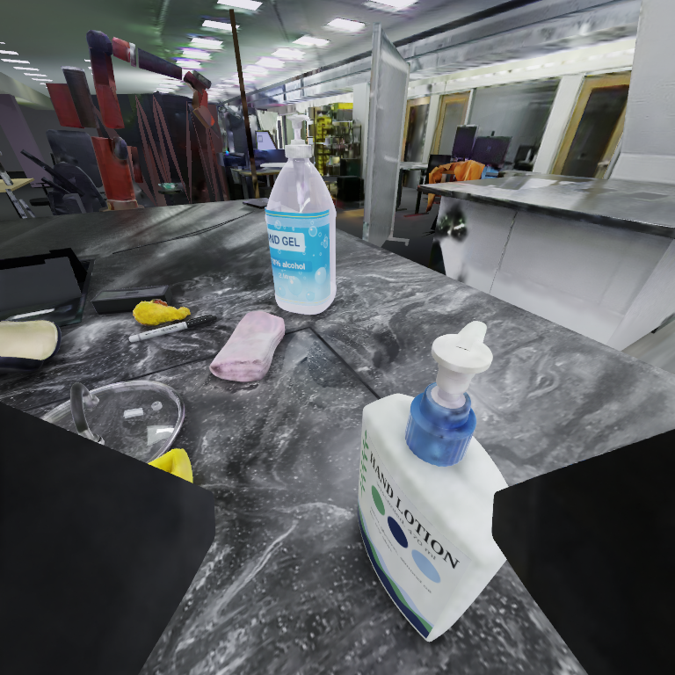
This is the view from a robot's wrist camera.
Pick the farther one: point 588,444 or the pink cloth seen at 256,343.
the pink cloth seen at 256,343
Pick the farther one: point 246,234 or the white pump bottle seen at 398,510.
point 246,234
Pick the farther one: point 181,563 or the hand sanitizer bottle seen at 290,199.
the hand sanitizer bottle seen at 290,199
